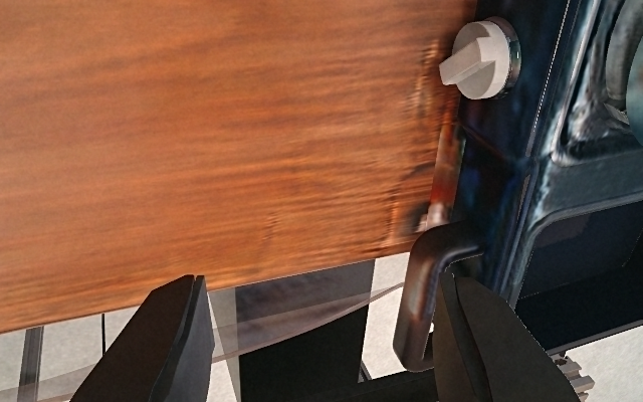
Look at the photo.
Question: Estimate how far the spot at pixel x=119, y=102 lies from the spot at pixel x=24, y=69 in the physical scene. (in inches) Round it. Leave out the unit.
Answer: 1

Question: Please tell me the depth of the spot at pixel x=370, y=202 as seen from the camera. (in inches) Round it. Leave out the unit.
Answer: 9

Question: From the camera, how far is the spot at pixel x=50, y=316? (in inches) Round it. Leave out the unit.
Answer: 8

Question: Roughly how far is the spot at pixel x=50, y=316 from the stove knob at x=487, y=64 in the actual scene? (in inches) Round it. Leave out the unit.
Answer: 8

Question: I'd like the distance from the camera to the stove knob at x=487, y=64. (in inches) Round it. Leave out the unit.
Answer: 7

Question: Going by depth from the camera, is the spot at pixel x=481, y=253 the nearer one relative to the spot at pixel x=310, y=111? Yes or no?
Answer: No

